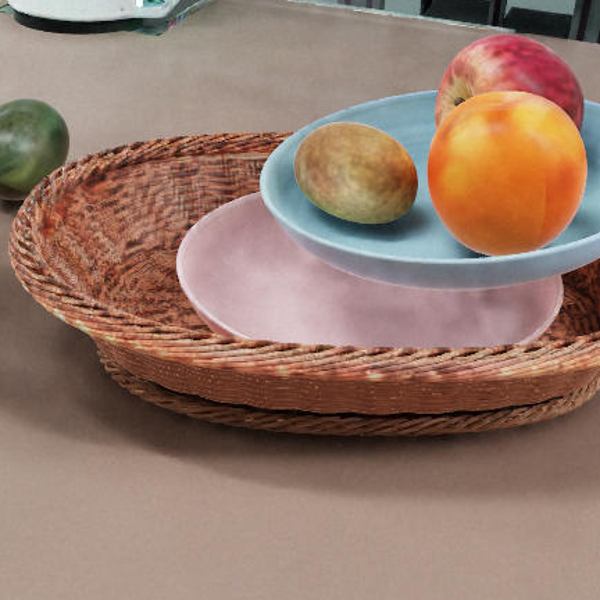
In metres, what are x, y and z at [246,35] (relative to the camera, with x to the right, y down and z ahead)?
(-0.055, -0.271, 1.011)

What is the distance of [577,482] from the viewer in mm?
439

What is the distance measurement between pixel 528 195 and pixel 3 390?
0.870 ft

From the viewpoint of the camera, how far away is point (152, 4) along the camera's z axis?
1003 millimetres

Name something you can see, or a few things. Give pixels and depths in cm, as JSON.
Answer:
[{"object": "orange fruit", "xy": [510, 186], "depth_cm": 41.1}, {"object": "brown wicker basket", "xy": [124, 234], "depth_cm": 55.8}, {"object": "brown green kiwi", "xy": [378, 185], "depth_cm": 45.6}, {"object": "green avocado", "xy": [24, 142], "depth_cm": 61.7}]

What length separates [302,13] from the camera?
3.595ft

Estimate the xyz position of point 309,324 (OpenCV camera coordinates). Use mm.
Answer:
(5, 12, 500)

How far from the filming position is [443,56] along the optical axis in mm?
987

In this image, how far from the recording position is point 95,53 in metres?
0.93

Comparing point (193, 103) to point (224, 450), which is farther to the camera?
point (193, 103)

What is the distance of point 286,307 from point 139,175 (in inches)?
5.05

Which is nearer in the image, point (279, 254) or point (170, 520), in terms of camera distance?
point (170, 520)

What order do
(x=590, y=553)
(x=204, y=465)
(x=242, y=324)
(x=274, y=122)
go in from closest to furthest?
1. (x=590, y=553)
2. (x=204, y=465)
3. (x=242, y=324)
4. (x=274, y=122)

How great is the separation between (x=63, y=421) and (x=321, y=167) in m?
0.17

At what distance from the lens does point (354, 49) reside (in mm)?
991

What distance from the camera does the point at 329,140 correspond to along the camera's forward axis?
0.47 m

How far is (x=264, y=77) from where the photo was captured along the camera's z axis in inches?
35.50

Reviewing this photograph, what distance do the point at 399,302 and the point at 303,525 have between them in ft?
0.51
